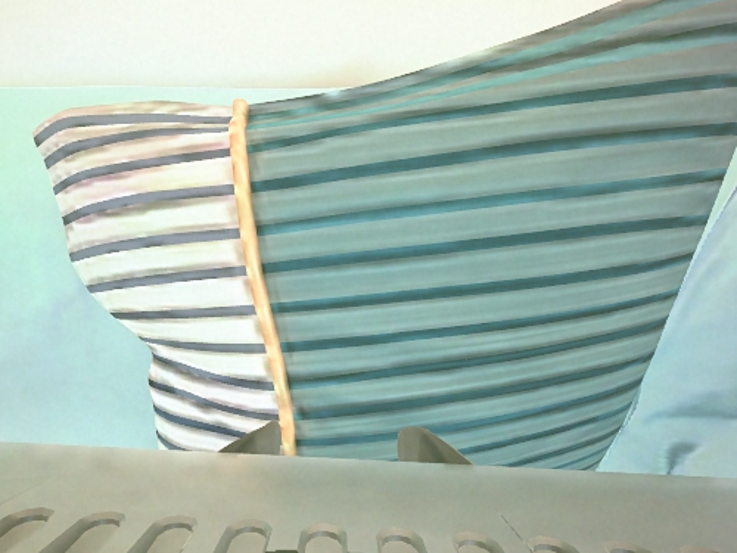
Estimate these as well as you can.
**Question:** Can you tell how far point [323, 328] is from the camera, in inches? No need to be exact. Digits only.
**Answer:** 10

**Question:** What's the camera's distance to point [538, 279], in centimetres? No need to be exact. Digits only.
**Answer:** 24

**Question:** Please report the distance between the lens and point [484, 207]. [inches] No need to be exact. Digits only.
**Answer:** 9

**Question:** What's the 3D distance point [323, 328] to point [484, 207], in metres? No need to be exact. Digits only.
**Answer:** 0.12

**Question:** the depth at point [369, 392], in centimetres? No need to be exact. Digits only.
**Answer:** 26

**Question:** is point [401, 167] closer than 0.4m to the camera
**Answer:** yes

